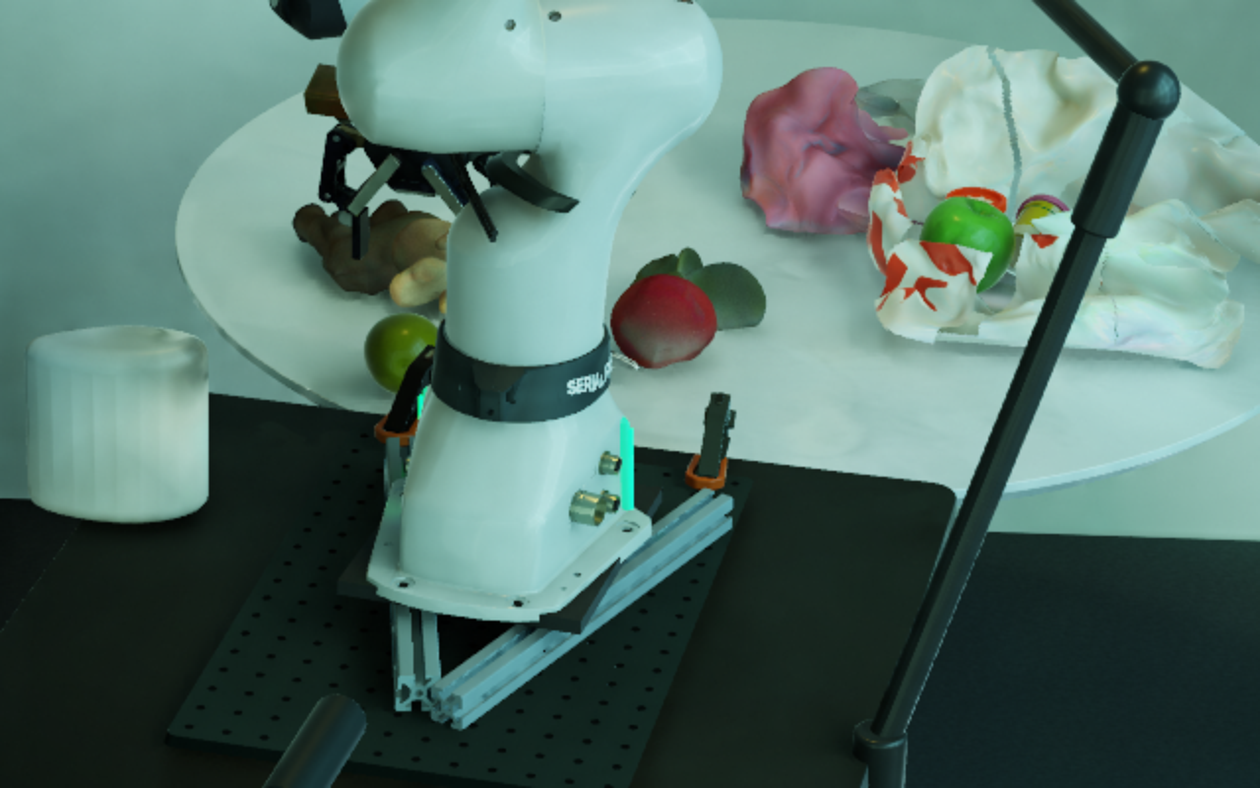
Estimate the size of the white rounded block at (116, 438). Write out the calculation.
Actual size: about 14.0 cm
Endpoints: (116, 325), (116, 522)
Size in the image = 522 - 325 = 197 px
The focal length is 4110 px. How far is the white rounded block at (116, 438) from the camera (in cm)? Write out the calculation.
Distance = focal length * actual size / size in the image = 4110 * 14.0 / 197 = 292.1 cm
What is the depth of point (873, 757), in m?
2.67
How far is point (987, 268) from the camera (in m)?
3.38
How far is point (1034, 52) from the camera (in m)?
3.54
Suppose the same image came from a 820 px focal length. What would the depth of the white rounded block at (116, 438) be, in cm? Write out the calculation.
Distance = focal length * actual size / size in the image = 820 * 14.0 / 197 = 58.3 cm
